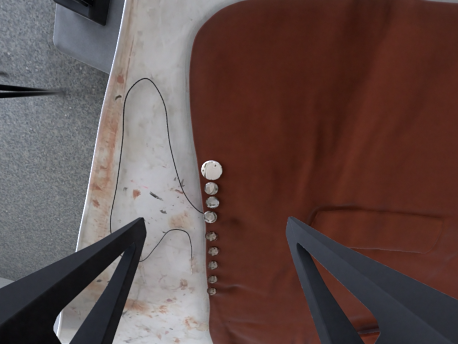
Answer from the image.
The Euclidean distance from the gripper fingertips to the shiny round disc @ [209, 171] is 58 mm.
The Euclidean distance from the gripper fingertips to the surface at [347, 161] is 136 mm.
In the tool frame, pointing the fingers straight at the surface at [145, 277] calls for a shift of 92 mm to the left and 150 mm down.
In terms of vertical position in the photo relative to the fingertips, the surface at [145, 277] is further down.
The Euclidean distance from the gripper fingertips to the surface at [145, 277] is 188 mm.
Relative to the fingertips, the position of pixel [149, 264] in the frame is lower.
